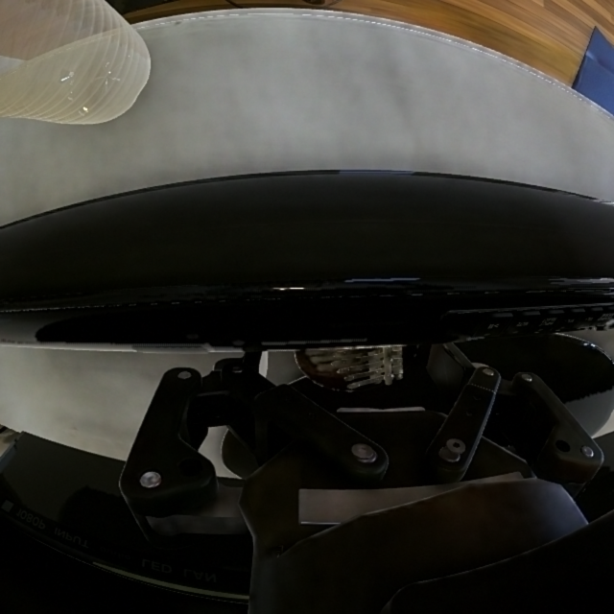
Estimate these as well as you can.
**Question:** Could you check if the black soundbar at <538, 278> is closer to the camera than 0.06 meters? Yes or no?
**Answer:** no

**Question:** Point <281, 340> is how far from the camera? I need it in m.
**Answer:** about 0.101 meters

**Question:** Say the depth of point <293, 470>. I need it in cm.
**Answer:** about 7.0 centimeters

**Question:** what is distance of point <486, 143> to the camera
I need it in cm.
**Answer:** about 14.4 centimeters

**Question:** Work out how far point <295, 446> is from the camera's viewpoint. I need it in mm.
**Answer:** about 79 millimeters

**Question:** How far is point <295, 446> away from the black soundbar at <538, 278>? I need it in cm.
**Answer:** about 9.4 centimeters

